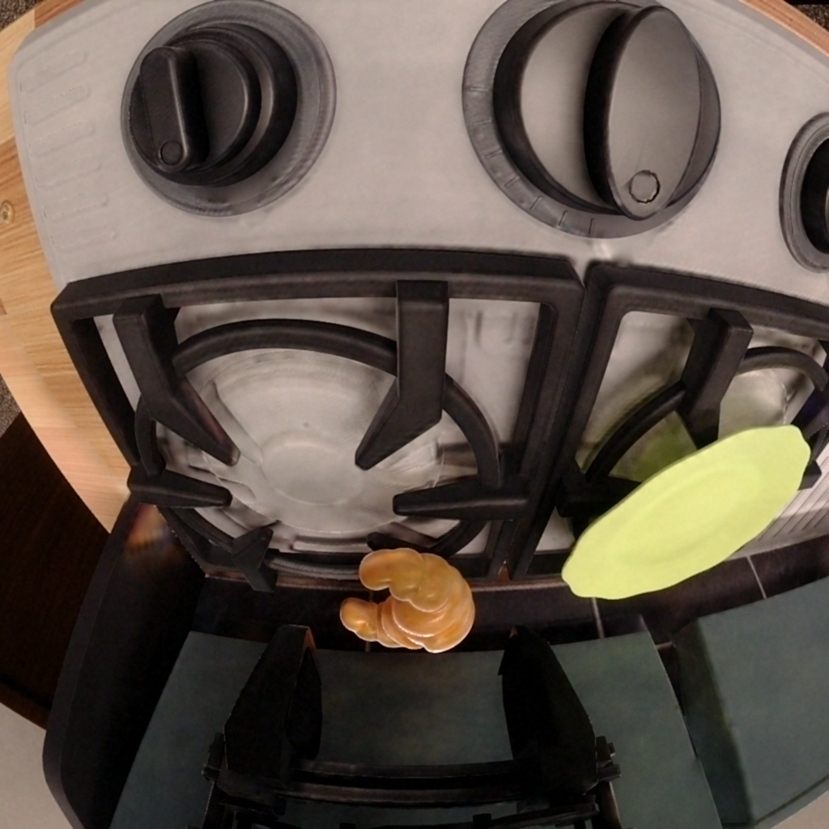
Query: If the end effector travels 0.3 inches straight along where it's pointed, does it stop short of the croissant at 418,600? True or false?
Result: True.
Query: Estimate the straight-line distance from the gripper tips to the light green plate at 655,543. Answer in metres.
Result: Around 0.093 metres.
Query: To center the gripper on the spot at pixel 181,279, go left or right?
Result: Left.
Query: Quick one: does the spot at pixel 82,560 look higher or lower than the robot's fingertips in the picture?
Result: Higher.
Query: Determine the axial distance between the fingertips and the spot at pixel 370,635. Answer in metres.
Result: Around 0.031 metres.
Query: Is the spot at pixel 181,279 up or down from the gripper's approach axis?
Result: Up.
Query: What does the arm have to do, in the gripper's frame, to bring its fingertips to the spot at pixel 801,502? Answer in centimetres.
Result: 24.7 centimetres to the right, 2.2 centimetres down and 7.4 centimetres forward.
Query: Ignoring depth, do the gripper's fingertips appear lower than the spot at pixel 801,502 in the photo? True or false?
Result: True.
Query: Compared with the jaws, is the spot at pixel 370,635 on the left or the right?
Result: Left.
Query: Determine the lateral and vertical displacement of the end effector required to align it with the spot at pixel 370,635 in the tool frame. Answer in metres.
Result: 0.017 metres to the left and 0.038 metres down.
